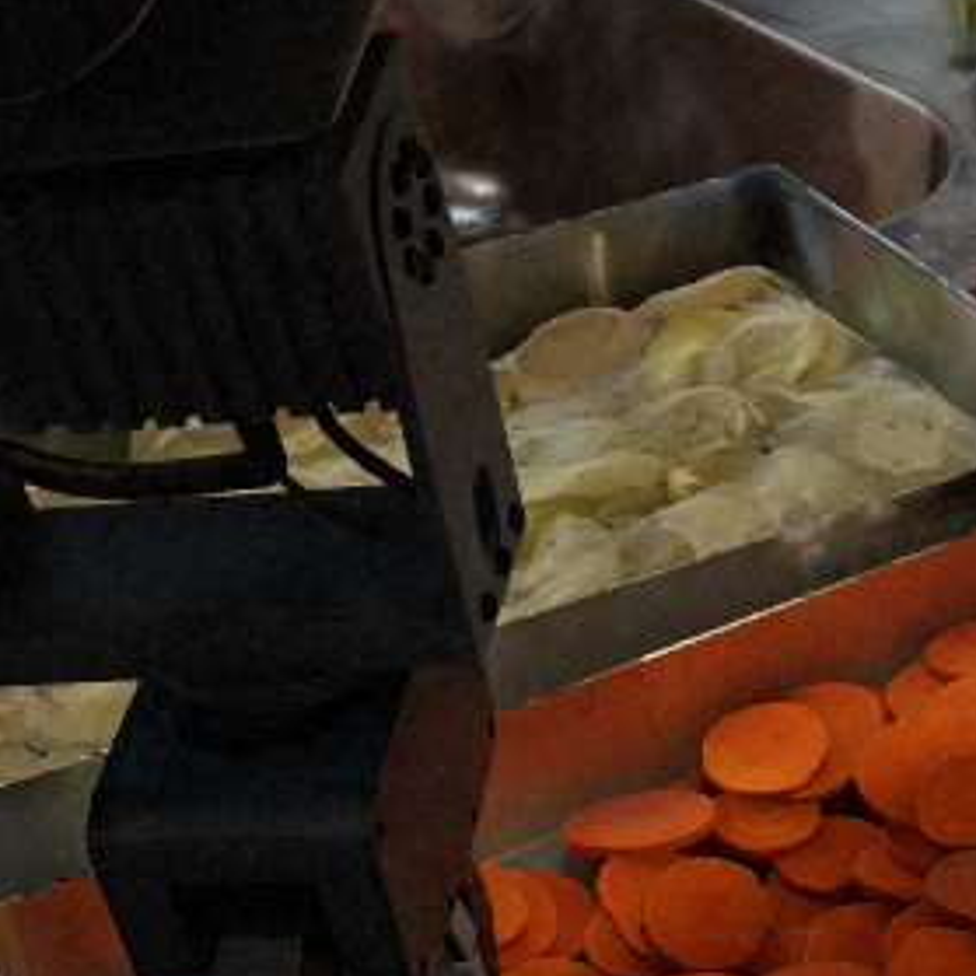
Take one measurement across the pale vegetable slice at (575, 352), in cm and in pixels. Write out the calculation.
Real size ≈ 5.4 cm
Edges: (507, 373), (654, 329)
Apparent size = √((654 − 507)² + (373 − 329)²) = 153 px
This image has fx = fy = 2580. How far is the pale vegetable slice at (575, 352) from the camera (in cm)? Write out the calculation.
Depth = focal length × real size ÷ apparent size = 2580 × 5.4 ÷ 153 = 91.1 cm
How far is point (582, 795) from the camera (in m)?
0.682
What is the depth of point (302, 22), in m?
0.371
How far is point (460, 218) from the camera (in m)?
1.358
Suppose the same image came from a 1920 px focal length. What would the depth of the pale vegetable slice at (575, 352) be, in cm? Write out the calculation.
Depth = focal length × real size ÷ apparent size = 1920 × 5.4 ÷ 153 = 67.8 cm
